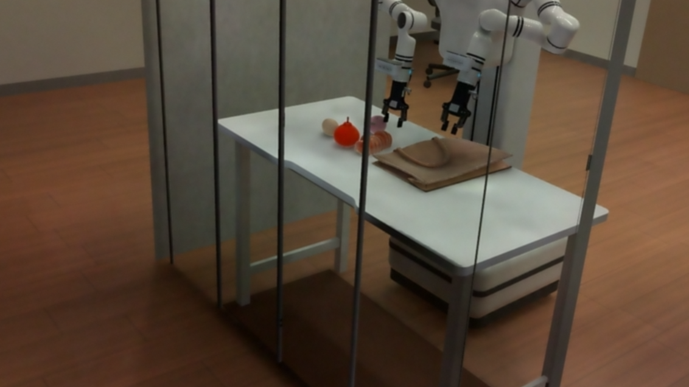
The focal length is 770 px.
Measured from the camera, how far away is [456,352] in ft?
6.60

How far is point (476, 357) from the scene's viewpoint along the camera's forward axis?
9.001ft

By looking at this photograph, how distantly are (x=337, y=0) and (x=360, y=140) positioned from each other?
1075 millimetres

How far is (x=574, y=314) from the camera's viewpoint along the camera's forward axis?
3.03 meters

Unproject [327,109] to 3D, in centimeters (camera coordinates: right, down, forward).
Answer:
(-6.1, -30.8, 284.4)

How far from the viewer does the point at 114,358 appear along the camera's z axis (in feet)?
8.65

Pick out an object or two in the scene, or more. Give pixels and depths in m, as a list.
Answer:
- round red fruit (347,135): 2.461 m
- brown handbag (432,158): 2.409 m

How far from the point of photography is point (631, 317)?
303.0 cm

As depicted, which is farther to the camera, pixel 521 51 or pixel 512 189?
pixel 521 51

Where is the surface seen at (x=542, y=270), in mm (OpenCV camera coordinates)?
(758, 294, 2947)

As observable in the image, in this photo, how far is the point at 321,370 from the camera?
2628mm

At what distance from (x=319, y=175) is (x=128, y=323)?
1.04m

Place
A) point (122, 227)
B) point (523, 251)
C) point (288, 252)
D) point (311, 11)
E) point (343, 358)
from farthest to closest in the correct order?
point (122, 227) > point (311, 11) > point (288, 252) > point (343, 358) > point (523, 251)

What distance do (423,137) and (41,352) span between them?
149.5cm

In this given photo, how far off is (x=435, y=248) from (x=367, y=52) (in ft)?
5.95

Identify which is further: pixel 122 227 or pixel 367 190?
pixel 122 227

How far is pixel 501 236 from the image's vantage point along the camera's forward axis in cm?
198.7

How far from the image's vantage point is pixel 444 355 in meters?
2.04
